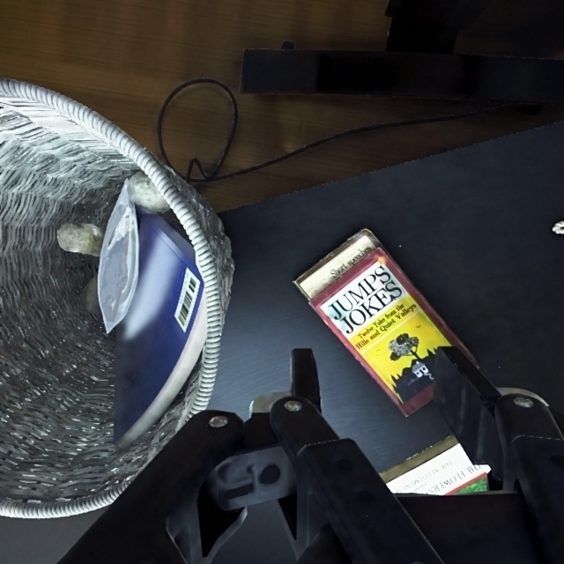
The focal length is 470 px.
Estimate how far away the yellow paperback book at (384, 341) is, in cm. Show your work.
Actual size ~ 10.4 cm
Edge pixels: (359, 362), (430, 304)
Size in the image = sqrt((430 - 359)**2 + (362 - 304)**2) = 92 px
Depth = focal length * actual size / size in the image = 470 * 10.4 / 92 = 53.1 cm
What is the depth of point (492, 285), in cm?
54.4
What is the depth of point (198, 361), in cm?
38.1
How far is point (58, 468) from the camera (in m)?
0.359
